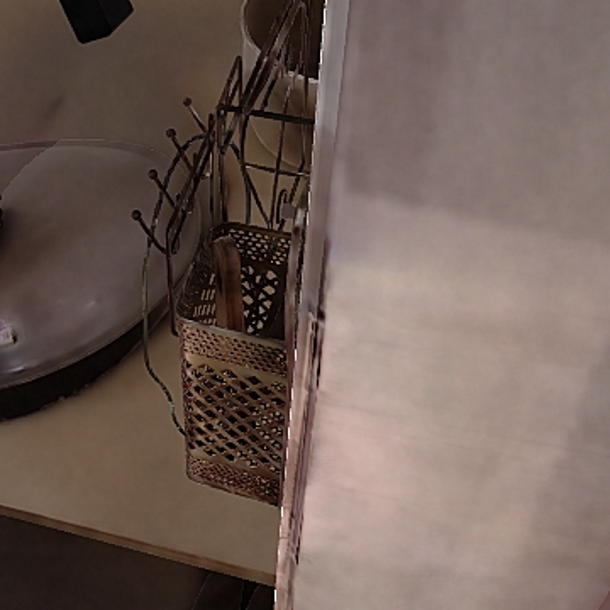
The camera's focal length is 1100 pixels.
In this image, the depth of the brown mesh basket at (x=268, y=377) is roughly 0.54 meters.
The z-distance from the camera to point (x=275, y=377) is 0.53 meters.
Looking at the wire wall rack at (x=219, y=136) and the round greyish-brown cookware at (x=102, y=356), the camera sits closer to the wire wall rack.
